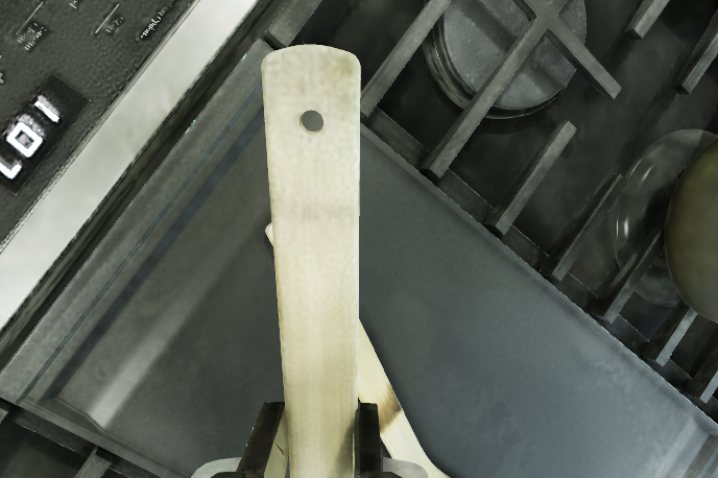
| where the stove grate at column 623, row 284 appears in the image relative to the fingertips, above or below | Above. |
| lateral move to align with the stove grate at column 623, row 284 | Right 20.1 cm. |
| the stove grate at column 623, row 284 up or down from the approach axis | Down. |
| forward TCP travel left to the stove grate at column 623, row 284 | 23.3 cm. |
